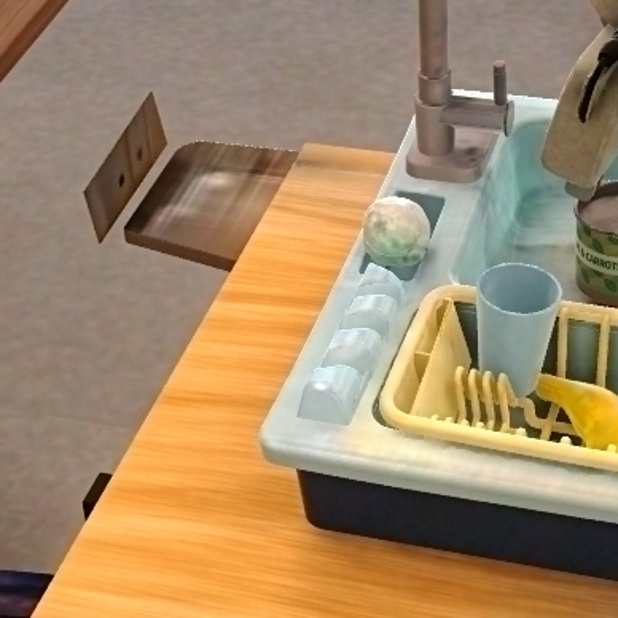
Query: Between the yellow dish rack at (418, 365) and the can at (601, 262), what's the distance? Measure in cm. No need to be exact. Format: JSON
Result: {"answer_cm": 17}
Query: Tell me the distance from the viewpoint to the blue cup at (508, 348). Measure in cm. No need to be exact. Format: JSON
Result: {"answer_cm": 105}
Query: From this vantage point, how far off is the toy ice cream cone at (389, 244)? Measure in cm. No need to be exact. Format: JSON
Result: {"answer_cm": 112}
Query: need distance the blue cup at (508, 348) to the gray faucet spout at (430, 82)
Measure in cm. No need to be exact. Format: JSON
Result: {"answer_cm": 22}
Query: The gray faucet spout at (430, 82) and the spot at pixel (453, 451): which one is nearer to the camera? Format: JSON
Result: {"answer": "spot at pixel (453, 451)"}
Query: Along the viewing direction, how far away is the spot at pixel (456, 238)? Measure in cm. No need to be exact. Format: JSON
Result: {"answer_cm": 116}
